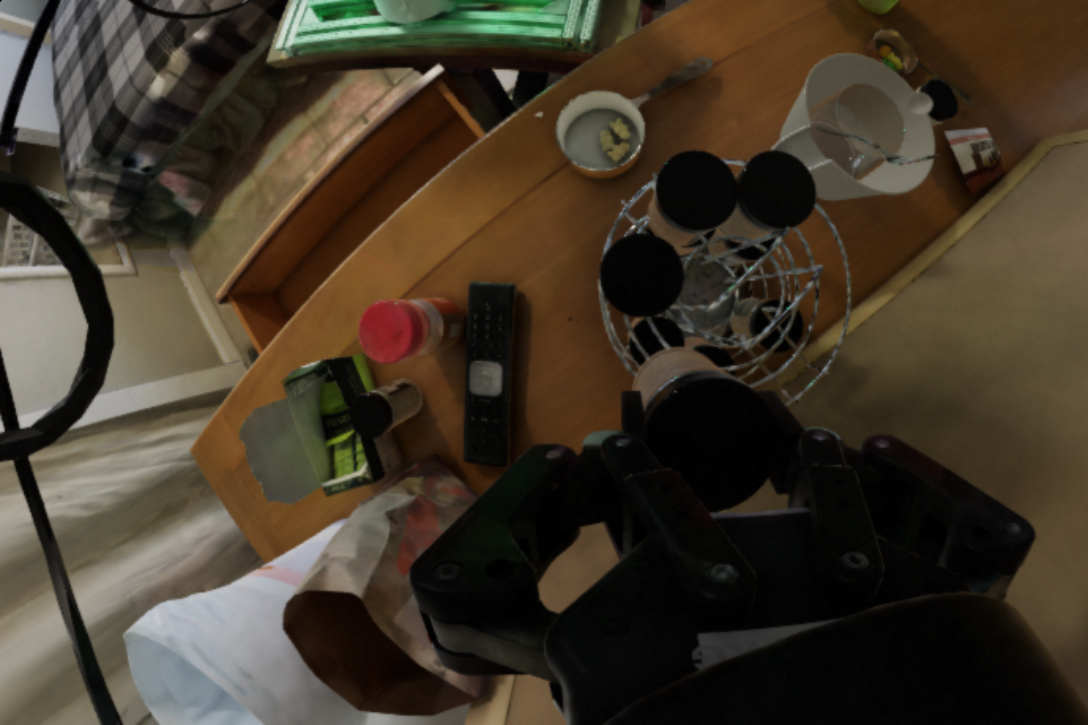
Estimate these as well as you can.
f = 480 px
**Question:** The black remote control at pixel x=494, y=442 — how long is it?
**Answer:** 18.9 cm

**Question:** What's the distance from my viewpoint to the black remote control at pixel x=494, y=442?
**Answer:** 48.4 cm

